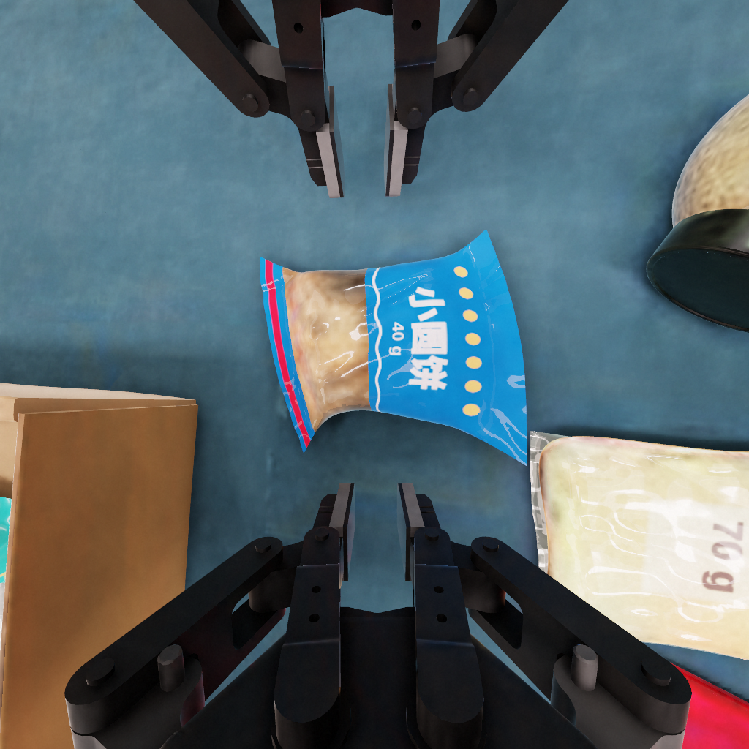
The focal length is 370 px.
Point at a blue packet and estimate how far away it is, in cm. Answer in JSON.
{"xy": [356, 358], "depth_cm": 18.0}
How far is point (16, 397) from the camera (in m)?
0.145
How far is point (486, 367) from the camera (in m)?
0.188
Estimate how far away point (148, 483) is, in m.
0.213
